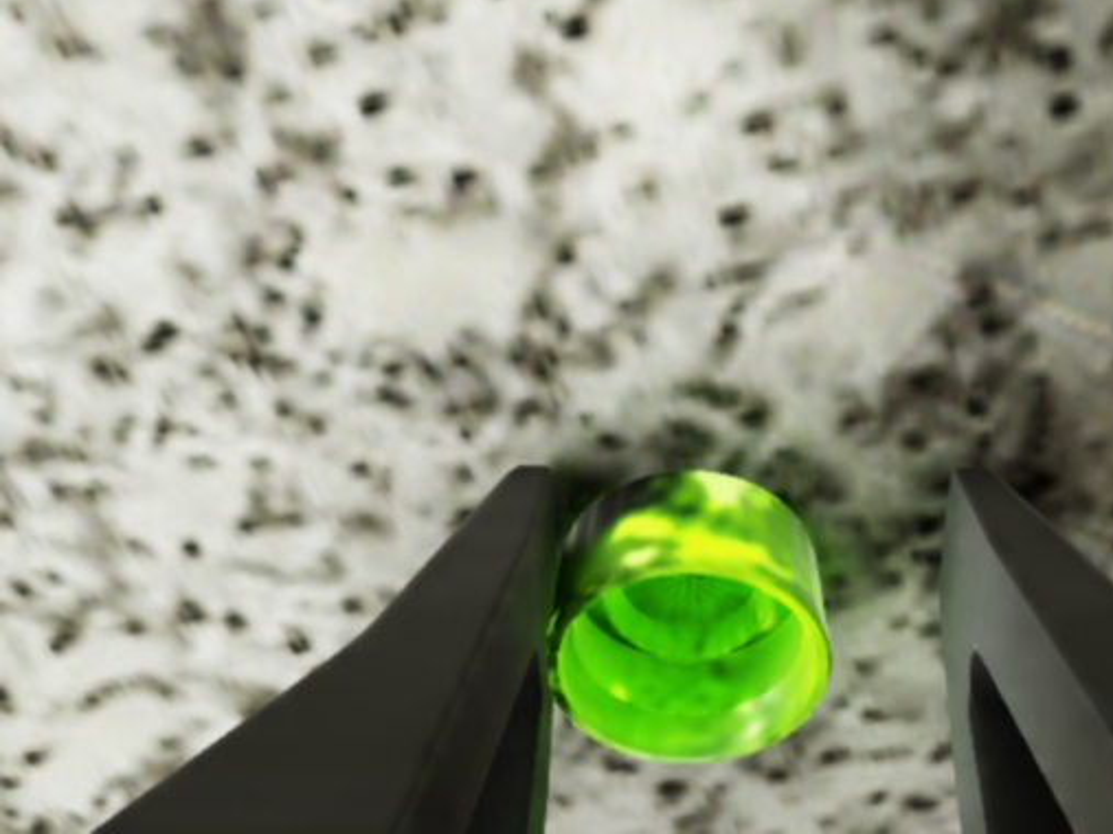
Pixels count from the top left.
From the image, the width of the open green cap seen at <666, 668> is estimated at 2.1cm.
Measured from the camera, the open green cap seen at <666, 668> is 13.8cm away.
